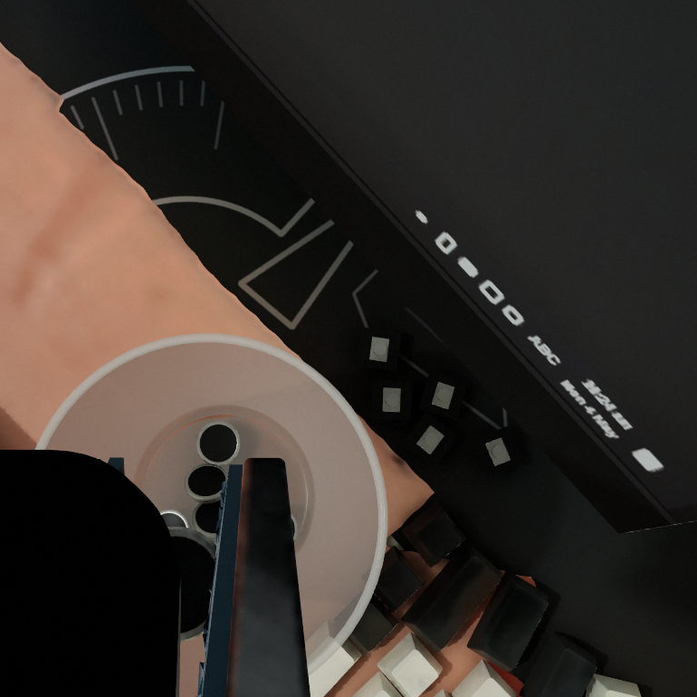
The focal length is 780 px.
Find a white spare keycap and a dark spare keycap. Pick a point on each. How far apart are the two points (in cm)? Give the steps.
White spare keycap: at (407, 672), depth: about 27.6 cm
Dark spare keycap: at (440, 531), depth: about 28.4 cm
Difference in the image plane: about 5.0 cm
Depth difference = 28.4 - 27.6 = 0.8 cm
Total distance = sqrt(difference in the image plane^2 + depth difference^2) = sqrt(5.0^2 + 0.8^2) = 5.1 cm
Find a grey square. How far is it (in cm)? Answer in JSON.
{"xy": [399, 397], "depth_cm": 29.4}
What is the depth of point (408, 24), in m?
0.134
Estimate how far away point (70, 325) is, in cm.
30.5
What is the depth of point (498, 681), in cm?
27.8
